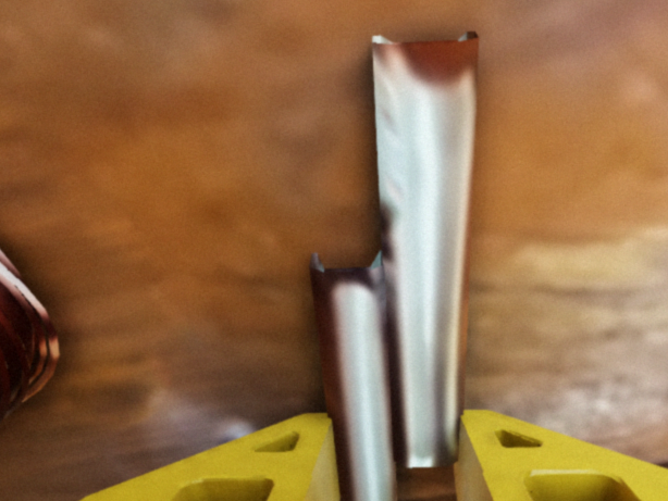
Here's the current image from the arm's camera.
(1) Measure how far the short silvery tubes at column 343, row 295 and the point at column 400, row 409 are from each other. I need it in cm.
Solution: Roughly 2.1 centimeters.
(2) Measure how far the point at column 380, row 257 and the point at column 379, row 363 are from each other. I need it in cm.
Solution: Roughly 1.5 centimeters.
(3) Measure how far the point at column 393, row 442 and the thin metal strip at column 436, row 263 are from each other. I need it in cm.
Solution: Roughly 3.2 centimeters.
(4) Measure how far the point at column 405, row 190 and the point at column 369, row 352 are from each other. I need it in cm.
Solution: Roughly 2.3 centimeters.
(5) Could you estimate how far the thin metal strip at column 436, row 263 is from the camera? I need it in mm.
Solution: Roughly 72 millimeters.
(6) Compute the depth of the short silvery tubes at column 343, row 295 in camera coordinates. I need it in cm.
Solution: Roughly 7.5 centimeters.
